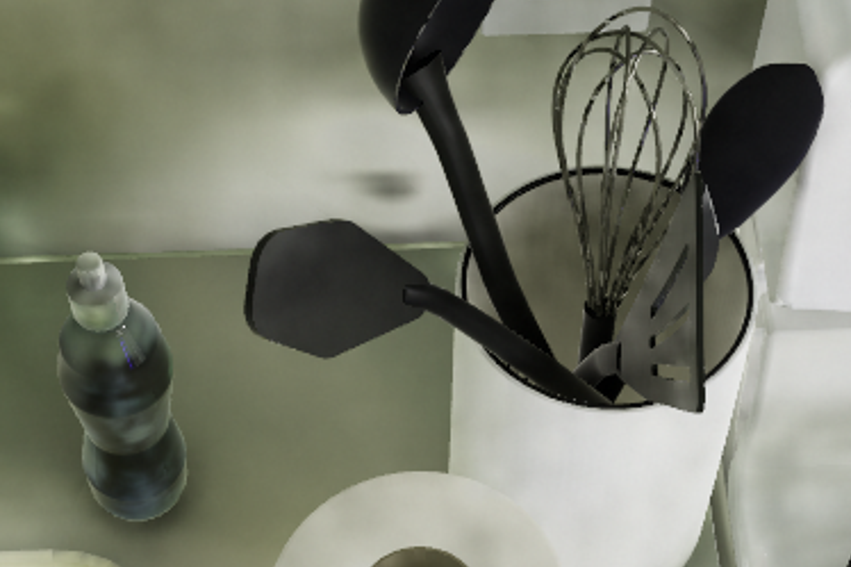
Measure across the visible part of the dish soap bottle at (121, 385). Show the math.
Physical size ≈ 4.5 cm
Edges: (63, 394), (172, 378)
Size in the image = √((172 - 63)² + (394 - 378)²) = 110 px
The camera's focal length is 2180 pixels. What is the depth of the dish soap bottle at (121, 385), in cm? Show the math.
Depth = focal length × physical size / size in the image = 2180 × 4.5 / 110 = 89.2 cm
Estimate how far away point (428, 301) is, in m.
0.757
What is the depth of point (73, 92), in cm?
95.6
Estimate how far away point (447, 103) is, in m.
0.807
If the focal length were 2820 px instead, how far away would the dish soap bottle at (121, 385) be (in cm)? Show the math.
Depth = focal length × physical size / size in the image = 2820 × 4.5 / 110 = 115.4 cm
